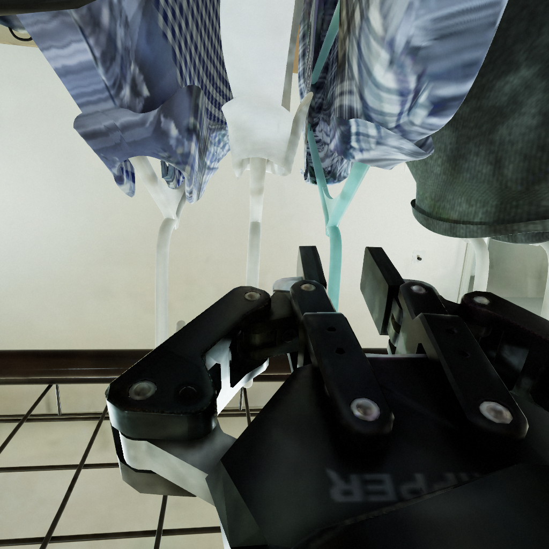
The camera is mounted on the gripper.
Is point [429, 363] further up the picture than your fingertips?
nope
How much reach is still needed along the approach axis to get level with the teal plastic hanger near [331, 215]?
2.1 in
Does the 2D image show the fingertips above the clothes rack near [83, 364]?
yep
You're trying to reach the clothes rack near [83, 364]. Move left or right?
left
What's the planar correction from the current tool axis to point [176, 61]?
left by 2.6 in; up by 3.2 in
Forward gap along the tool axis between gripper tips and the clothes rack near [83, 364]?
0.9 in
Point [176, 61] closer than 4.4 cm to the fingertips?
nope
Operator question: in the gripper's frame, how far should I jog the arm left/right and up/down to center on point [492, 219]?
right by 3.2 in; up by 0.5 in
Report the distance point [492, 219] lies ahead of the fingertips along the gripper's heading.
1.0 in
